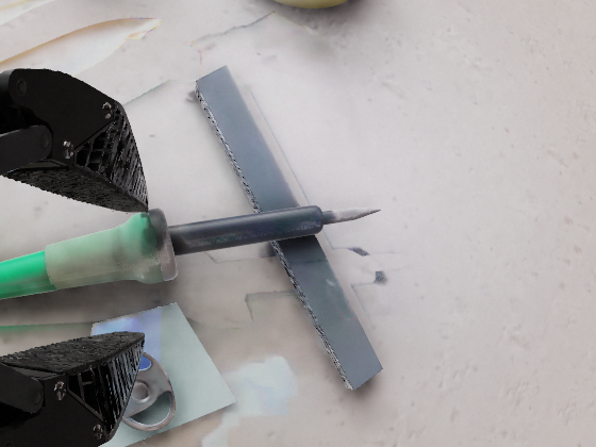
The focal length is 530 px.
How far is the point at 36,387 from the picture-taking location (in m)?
0.111

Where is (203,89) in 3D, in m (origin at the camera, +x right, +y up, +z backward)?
(-0.046, 0.066, -0.253)

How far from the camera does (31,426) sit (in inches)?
4.23

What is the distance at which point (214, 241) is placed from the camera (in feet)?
0.753

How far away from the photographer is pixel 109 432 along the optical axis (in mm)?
146

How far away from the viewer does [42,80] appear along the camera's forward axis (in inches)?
4.48

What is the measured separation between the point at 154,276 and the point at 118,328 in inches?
1.36

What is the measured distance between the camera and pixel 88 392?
5.47 inches

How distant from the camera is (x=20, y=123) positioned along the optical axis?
114 mm

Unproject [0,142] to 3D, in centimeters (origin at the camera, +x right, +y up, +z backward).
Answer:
(-6.3, 1.7, -10.0)

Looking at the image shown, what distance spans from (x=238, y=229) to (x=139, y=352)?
0.074m

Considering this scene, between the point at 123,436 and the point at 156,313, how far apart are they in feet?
0.195

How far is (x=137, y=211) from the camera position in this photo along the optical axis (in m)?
0.195

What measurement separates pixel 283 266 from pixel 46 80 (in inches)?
6.43
